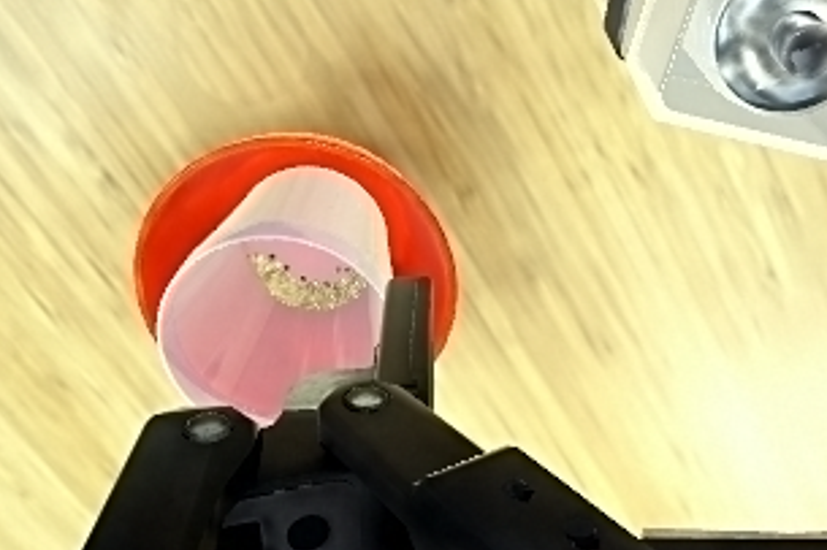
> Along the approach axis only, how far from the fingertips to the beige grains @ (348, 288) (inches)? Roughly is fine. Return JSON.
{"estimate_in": 7}
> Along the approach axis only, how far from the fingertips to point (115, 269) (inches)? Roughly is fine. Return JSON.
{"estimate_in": 8}
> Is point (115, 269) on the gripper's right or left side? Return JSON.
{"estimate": "left"}
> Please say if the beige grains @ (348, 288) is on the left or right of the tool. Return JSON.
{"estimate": "left"}
